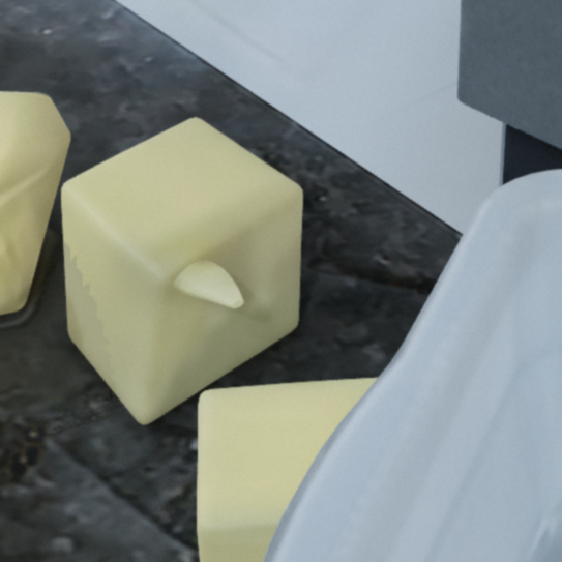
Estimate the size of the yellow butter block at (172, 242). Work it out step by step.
Real span ≈ 10.4 cm
Edges: (116, 155), (248, 359)
Span in the image = √((248 − 116)² + (359 − 155)²) = 243 px
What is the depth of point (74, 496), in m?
0.710
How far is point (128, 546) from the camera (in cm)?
68.7
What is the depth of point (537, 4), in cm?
103.4
